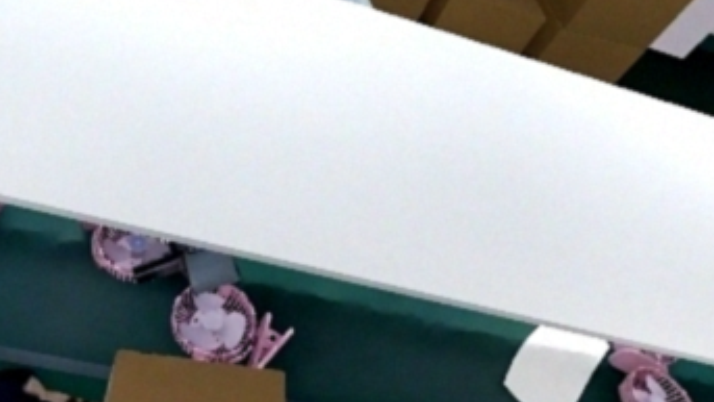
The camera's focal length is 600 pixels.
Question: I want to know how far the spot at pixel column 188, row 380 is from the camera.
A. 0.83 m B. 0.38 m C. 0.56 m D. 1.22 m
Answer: A

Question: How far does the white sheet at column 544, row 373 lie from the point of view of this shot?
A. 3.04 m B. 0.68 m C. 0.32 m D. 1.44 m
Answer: D

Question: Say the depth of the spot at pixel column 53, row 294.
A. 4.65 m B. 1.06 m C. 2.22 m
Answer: B

